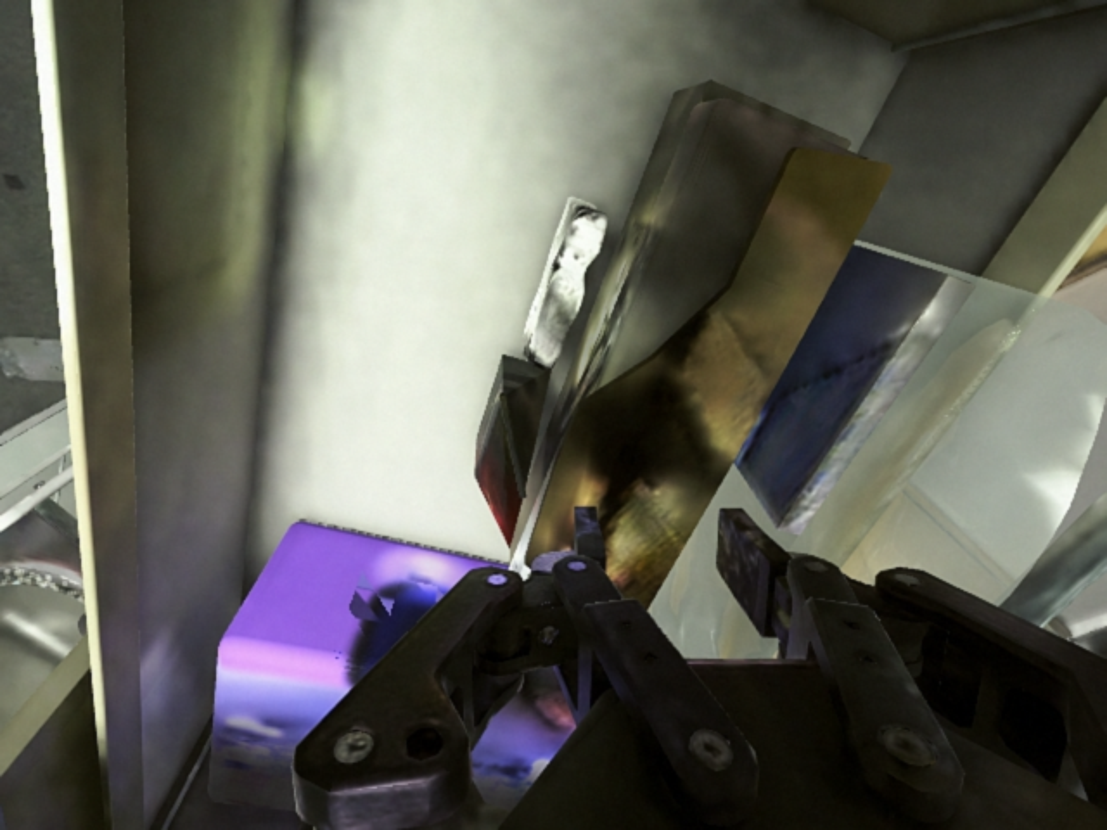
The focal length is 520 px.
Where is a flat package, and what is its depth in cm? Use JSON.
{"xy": [732, 365], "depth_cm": 25.6}
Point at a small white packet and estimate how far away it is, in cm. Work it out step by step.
Position in the image: (587, 230)
Edge pixels: (533, 366), (591, 204)
Apparent span = sqrt((591 - 533)**2 + (366 - 204)**2) = 172 px
Actual span ~ 9.6 cm
Distance = focal length * actual span / apparent span = 520 * 9.6 / 172 = 29.0 cm
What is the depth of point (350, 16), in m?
0.28
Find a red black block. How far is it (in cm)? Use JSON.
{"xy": [523, 407], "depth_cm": 29.8}
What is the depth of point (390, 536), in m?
0.44
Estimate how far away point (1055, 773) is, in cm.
9.0
